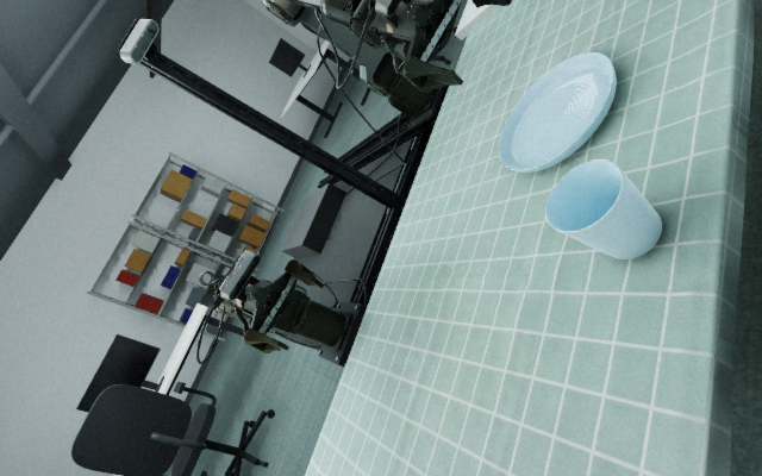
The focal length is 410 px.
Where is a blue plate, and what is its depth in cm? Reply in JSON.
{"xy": [562, 111], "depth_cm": 57.4}
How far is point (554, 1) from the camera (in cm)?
74.0
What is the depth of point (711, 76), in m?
0.41
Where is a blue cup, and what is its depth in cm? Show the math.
Location: (620, 221)
Endpoints: (564, 176), (642, 254)
Span in the image = √((642 − 564)² + (254 − 176)²) = 110 px
Physical span ≈ 10.0 cm
Depth = focal length × physical span ÷ span in the image = 410 × 10.0 ÷ 110 = 37.3 cm
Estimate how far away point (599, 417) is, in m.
0.35
